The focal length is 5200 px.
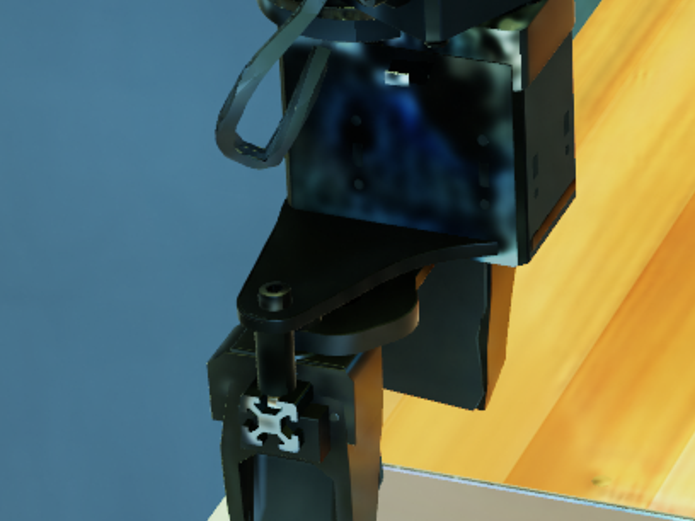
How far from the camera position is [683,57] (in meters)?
1.184

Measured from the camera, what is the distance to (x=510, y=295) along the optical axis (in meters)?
0.988

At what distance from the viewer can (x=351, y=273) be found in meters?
0.910

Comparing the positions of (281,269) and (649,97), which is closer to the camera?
(281,269)

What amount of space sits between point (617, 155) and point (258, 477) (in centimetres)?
23.0

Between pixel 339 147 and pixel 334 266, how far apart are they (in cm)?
2.2

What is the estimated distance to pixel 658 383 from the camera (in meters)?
1.064

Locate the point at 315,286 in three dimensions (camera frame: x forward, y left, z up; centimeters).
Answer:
(90.7, 0.5, -0.5)

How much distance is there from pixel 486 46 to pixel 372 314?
5.3 centimetres

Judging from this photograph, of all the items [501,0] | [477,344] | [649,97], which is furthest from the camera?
[649,97]

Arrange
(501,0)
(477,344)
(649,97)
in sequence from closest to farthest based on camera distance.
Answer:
(501,0) < (477,344) < (649,97)

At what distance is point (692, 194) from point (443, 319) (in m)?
0.162

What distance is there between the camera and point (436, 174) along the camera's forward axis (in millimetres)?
915

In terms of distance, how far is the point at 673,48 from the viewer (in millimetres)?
1188

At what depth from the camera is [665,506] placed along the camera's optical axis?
3.361ft

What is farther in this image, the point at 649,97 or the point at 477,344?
the point at 649,97

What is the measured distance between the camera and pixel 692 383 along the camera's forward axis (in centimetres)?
106.3

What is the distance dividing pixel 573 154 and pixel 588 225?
18.8 cm

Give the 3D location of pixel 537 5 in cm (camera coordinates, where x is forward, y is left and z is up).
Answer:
(90.2, -3.3, 4.4)

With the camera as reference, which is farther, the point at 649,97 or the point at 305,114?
the point at 649,97

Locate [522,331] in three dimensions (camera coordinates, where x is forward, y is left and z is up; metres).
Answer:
(1.084, -0.036, -0.015)

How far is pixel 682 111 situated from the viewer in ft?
3.813

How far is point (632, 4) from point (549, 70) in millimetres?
297
